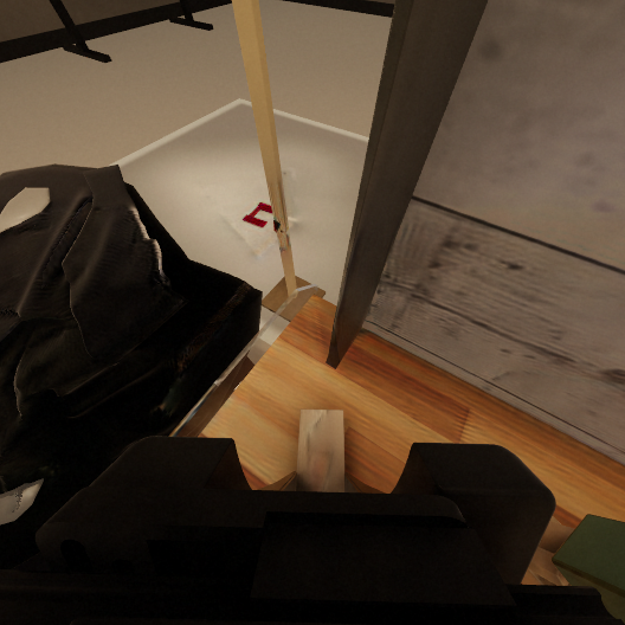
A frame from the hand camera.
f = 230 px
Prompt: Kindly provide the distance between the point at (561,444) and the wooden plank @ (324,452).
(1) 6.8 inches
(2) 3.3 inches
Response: (1) 6.8 inches

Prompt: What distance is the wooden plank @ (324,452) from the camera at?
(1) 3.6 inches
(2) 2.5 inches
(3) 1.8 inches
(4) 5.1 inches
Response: (4) 5.1 inches

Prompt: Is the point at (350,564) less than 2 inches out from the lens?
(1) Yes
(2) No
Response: (1) Yes

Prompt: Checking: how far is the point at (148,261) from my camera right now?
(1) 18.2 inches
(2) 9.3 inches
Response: (2) 9.3 inches

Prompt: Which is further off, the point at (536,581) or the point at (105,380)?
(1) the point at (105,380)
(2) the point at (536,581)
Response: (1) the point at (105,380)

